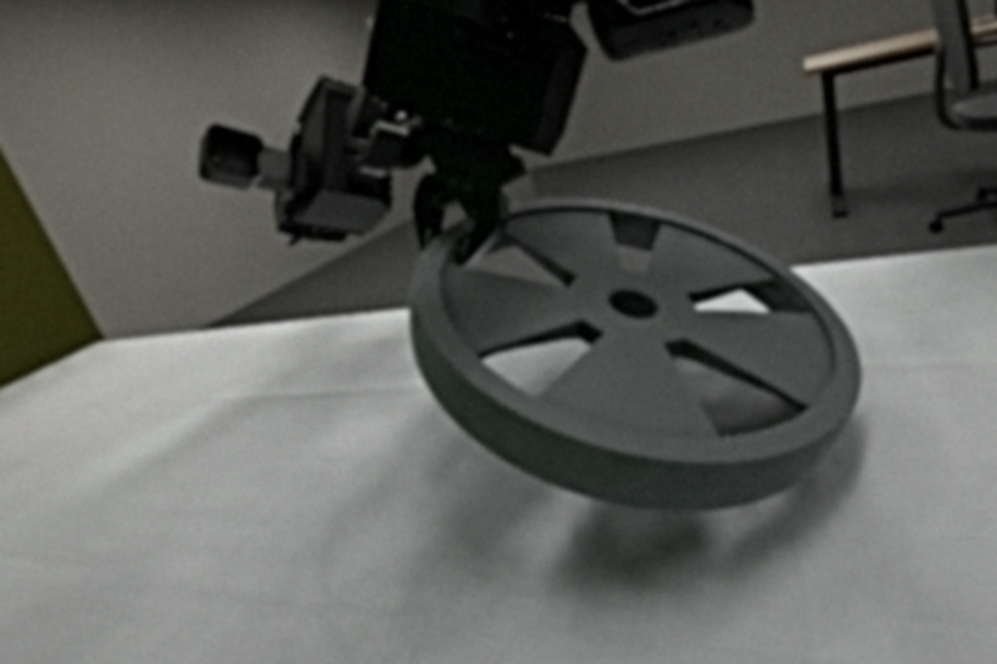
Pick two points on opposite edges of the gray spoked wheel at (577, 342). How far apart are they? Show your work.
Physical span ≈ 25.4 cm
Edges: (410, 301), (852, 411)
Span in the image = √((852 − 410)² + (411 − 301)²) = 455 px
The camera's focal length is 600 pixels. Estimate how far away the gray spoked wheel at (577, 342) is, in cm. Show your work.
Distance from the camera = focal length × physical span / span in the image = 600 × 25.4 / 455 = 33.5 cm
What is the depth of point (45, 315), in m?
1.019
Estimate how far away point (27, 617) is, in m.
0.397
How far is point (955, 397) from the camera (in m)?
0.378
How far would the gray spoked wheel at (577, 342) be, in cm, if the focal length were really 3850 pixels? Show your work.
Distance from the camera = focal length × physical span / span in the image = 3850 × 25.4 / 455 = 214.9 cm
